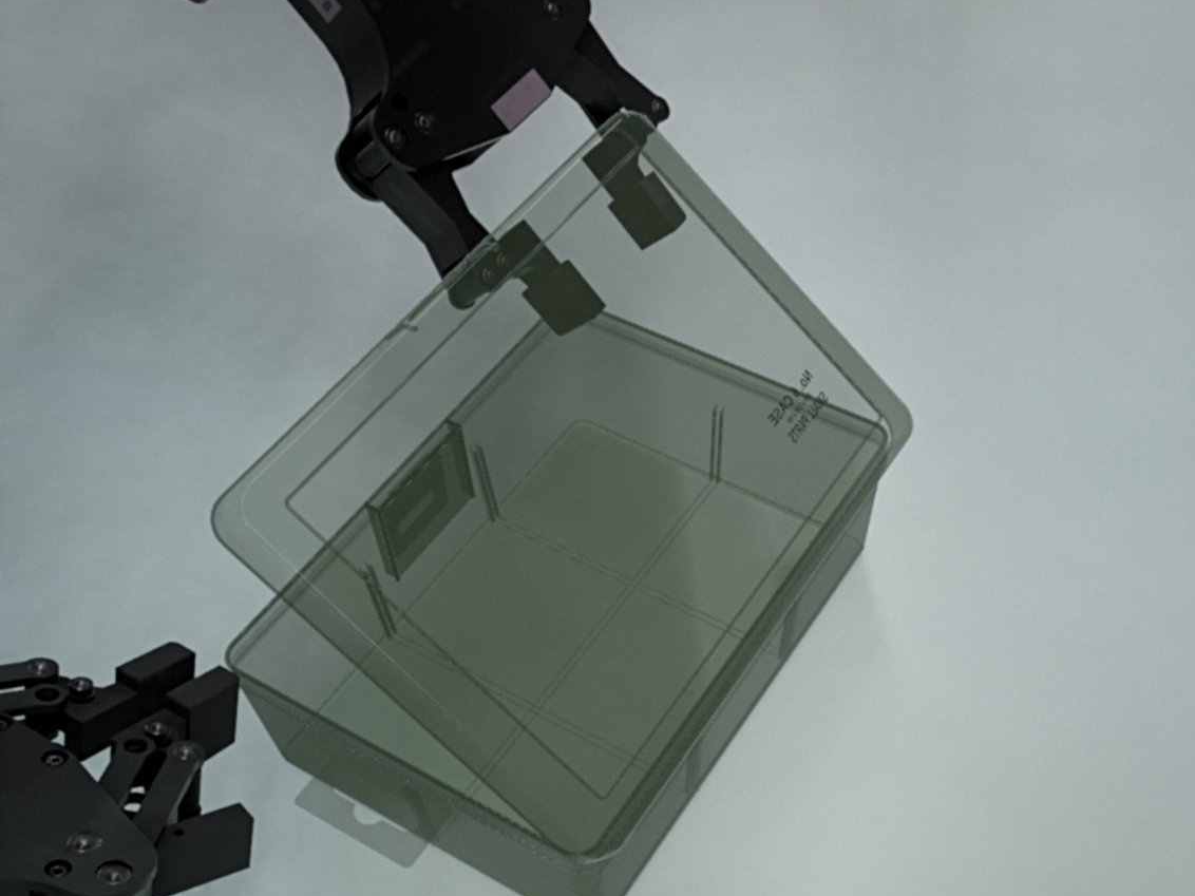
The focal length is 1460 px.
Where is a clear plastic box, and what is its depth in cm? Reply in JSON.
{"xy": [606, 461], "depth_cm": 34.8}
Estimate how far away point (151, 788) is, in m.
0.294
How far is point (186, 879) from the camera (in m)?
0.293
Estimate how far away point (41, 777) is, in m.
0.285
